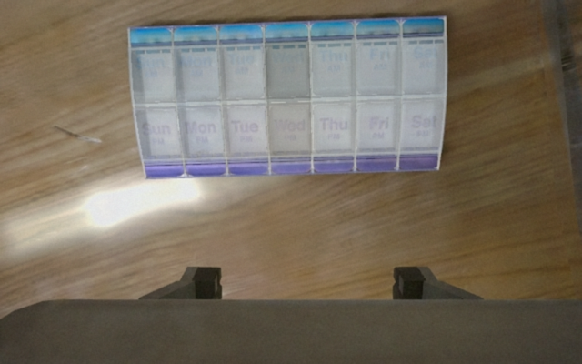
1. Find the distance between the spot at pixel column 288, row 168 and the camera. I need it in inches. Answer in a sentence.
Seen from the camera, the spot at pixel column 288, row 168 lies at a depth of 13.4 inches.
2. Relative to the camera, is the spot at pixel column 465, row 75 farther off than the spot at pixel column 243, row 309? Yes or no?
yes
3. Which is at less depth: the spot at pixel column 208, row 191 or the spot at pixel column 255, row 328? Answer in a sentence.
Of the spot at pixel column 208, row 191 and the spot at pixel column 255, row 328, the shallower in depth is the spot at pixel column 255, row 328.
